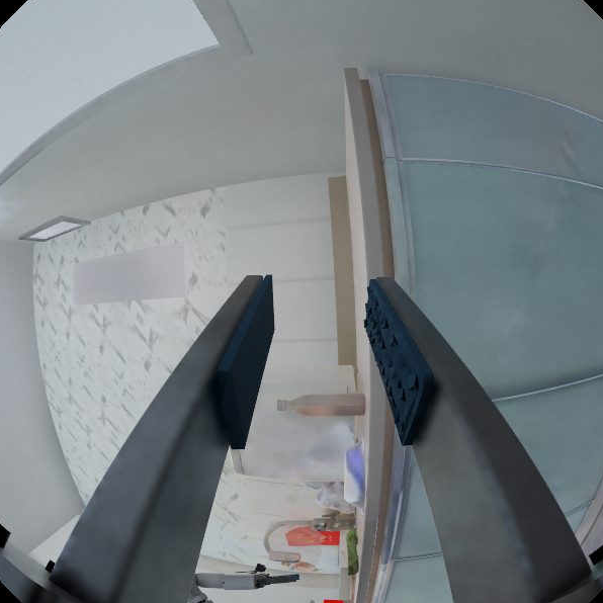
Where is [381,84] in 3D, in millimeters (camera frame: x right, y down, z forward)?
(136, -373, 375)

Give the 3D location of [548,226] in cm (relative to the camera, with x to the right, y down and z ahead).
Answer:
(42.1, -13.1, 34.3)

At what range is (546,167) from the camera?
33.5 cm

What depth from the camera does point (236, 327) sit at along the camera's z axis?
0.059 metres

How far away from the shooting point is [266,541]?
0.845 meters

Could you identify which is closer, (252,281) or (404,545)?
(252,281)

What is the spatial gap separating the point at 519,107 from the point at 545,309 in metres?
0.382

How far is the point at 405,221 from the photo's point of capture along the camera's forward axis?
15.06 inches

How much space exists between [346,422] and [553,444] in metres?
0.458

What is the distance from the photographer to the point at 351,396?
49.2 centimetres

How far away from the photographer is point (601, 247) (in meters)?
0.320

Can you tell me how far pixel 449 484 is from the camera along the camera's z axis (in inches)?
1.23

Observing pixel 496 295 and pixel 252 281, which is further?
pixel 496 295

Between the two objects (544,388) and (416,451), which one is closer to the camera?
(416,451)

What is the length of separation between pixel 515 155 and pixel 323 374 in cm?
64.3

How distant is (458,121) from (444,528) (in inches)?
20.92

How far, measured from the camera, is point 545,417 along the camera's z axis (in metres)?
0.352
